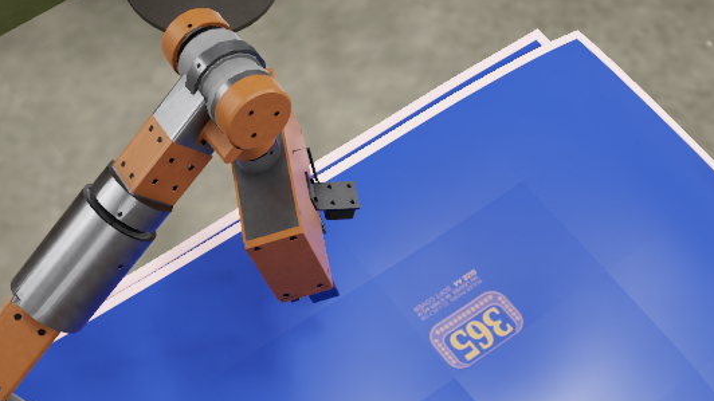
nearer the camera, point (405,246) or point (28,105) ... Point (405,246)
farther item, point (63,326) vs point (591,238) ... Point (591,238)
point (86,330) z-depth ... 41.4 in
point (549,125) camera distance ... 45.8 in
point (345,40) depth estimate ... 98.3 in
